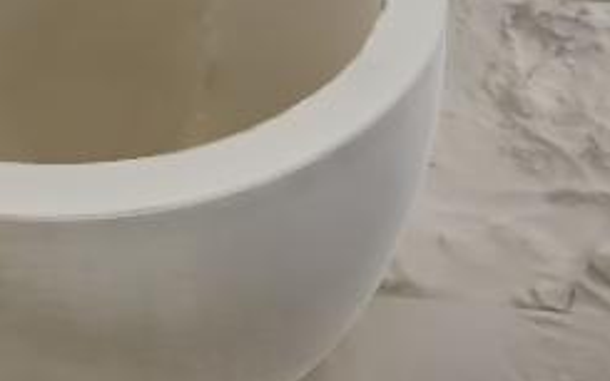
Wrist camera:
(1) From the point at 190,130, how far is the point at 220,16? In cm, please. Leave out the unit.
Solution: 5.2
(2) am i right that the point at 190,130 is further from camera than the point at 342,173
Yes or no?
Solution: yes
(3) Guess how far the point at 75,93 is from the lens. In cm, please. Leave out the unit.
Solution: 47.7
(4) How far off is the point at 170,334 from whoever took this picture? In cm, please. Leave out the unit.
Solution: 30.4
